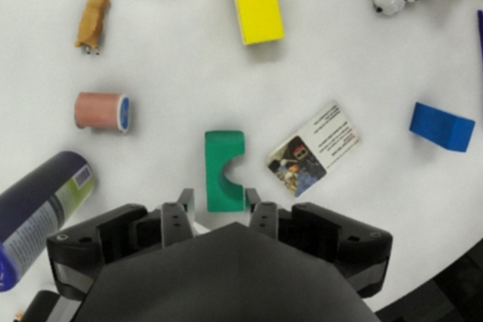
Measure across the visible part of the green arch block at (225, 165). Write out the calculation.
True size: about 6.6 cm
Opposite edges: (225, 130), (225, 212)
Size in the image = 212 - 130 = 82 px
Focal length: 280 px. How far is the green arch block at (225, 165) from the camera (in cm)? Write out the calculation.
Depth = focal length * true size / size in the image = 280 * 6.6 / 82 = 22.5 cm
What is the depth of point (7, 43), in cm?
20.8
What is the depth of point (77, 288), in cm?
8.2
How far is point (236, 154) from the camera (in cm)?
20.6
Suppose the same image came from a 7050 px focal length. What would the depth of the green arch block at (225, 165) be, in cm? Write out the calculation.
Depth = focal length * true size / size in the image = 7050 * 6.6 / 82 = 567.4 cm
